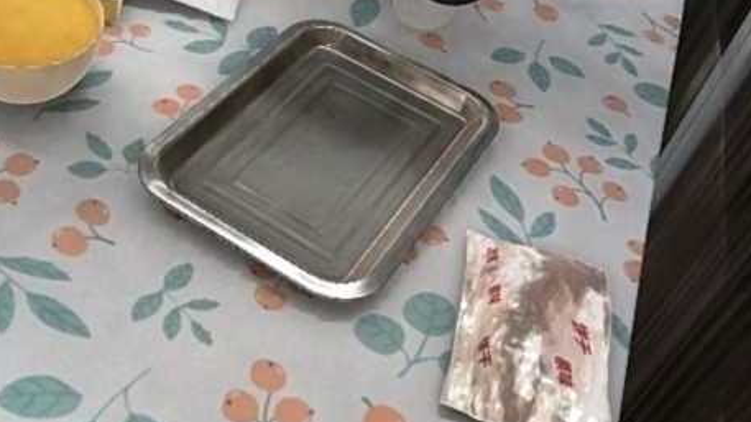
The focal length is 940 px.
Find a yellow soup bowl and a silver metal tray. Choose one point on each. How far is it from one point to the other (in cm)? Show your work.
Yellow soup bowl: at (55, 17), depth ≈ 67.5 cm
Silver metal tray: at (311, 127), depth ≈ 70.6 cm
Difference across the image ≈ 20.0 cm
Depth difference = 70.6 − 67.5 = 3.1 cm
Straight-line distance = √(difference across the image² + depth difference²) = √(20.0² + 3.1²) = 20.2 cm
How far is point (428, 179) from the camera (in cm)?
68.5
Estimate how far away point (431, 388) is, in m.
0.569
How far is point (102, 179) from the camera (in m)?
0.640
